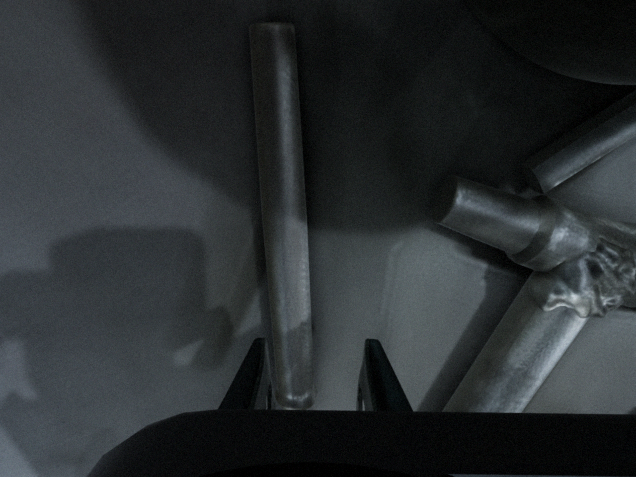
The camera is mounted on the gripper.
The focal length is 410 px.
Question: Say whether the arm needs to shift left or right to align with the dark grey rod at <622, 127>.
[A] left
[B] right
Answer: [B]

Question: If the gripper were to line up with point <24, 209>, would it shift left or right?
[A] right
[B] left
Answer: [B]

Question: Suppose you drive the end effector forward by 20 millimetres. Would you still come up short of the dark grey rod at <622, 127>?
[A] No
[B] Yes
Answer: [B]

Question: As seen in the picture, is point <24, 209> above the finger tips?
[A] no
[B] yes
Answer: [B]

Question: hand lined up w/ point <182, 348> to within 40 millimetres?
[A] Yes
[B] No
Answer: [B]

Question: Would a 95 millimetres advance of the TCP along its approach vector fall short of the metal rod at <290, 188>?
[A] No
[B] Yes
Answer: [A]

